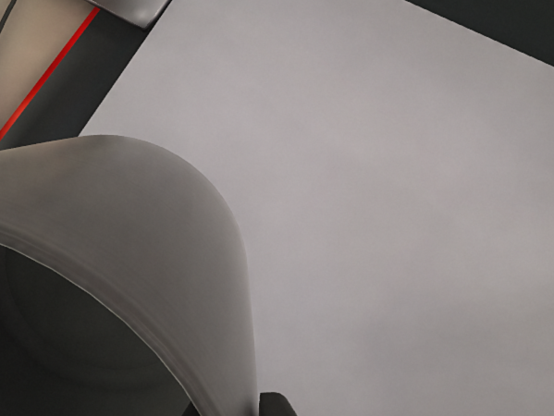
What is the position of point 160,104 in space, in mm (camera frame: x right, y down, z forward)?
(-42, -37, 302)

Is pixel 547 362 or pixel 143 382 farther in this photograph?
pixel 547 362

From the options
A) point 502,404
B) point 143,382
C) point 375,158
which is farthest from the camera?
point 375,158

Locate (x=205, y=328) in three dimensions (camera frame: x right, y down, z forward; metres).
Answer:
(-0.009, 0.014, 0.102)

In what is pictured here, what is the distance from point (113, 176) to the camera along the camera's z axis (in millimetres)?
129

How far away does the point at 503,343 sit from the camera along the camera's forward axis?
0.888 feet

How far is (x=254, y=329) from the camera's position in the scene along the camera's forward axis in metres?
0.27

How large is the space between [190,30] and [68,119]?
0.06 meters

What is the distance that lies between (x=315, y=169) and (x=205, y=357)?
0.658 feet

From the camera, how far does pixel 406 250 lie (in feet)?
0.93

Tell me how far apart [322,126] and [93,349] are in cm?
13.3

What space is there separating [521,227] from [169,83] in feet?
0.43

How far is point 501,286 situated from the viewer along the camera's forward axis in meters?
0.28

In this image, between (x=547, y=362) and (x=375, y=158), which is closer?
(x=547, y=362)

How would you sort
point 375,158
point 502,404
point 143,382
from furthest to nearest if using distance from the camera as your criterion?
point 375,158
point 502,404
point 143,382

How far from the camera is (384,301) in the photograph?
276 millimetres

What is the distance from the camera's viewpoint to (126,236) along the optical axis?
104 millimetres

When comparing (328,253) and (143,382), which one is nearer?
(143,382)

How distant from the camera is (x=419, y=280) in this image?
0.28 metres

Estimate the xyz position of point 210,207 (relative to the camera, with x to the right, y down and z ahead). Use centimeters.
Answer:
(-1.3, 0.0, 15.9)

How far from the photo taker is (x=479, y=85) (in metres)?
0.30

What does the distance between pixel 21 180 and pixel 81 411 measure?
0.10 m

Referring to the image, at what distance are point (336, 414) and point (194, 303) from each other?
170 millimetres
